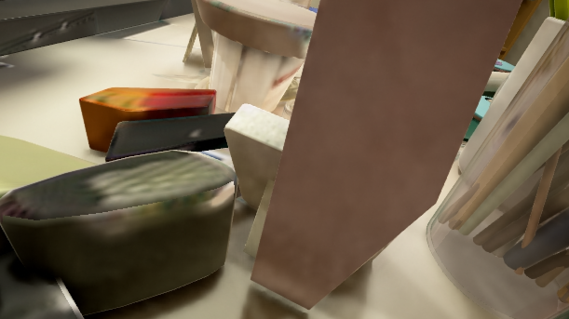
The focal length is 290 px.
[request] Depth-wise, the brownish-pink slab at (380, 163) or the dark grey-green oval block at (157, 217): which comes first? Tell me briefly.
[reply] The brownish-pink slab, by the look of it.
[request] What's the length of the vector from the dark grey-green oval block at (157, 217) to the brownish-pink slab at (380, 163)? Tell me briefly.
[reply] Looks like 57 mm.
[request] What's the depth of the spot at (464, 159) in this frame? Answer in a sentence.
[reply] The spot at (464, 159) sits about 207 mm away.
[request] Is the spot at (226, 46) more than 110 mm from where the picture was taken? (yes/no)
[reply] Yes.
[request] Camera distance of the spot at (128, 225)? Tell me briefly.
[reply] 72 mm, roughly.
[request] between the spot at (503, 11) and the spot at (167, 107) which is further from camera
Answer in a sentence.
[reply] The spot at (167, 107) is the farther one.
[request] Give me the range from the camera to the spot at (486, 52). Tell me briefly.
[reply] Depth: 31 mm.
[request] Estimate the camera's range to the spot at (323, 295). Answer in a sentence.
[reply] I'd say 90 mm.
